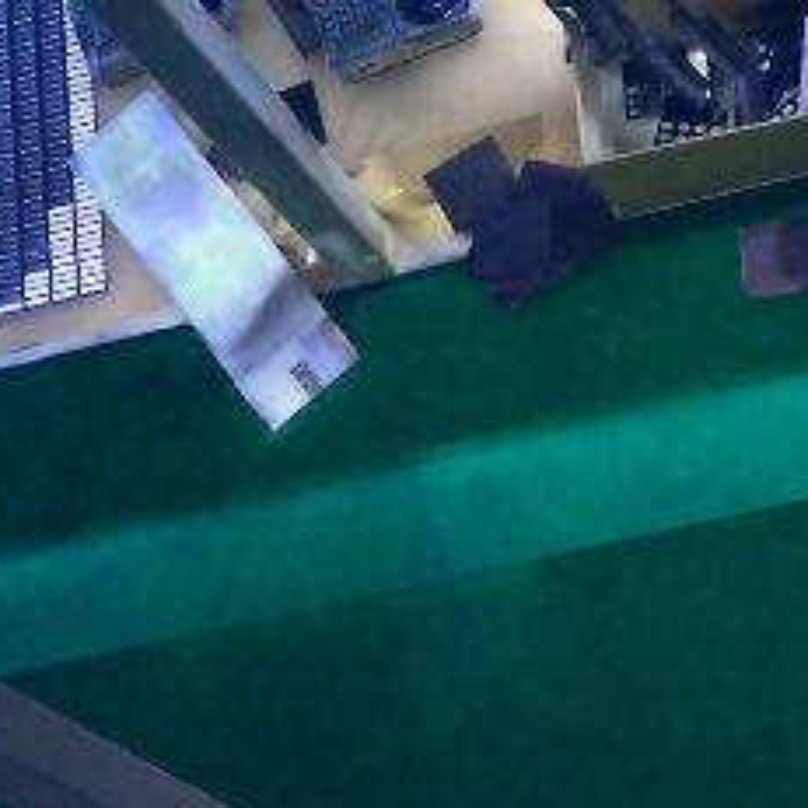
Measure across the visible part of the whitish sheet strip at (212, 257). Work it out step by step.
Actual size ≈ 7.9 cm
Opposite edges: (168, 292), (257, 224)
Size in the image = √((257 − 168)² + (292 − 224)²) = 112 px
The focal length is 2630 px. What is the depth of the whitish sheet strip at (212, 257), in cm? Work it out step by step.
Depth = focal length × actual size ÷ size in the image = 2630 × 7.9 ÷ 112 = 185.5 cm
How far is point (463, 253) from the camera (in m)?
1.790
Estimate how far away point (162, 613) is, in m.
1.768
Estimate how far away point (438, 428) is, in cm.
175.7
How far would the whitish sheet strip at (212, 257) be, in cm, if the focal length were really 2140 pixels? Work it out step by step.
Depth = focal length × actual size ÷ size in the image = 2140 × 7.9 ÷ 112 = 150.9 cm
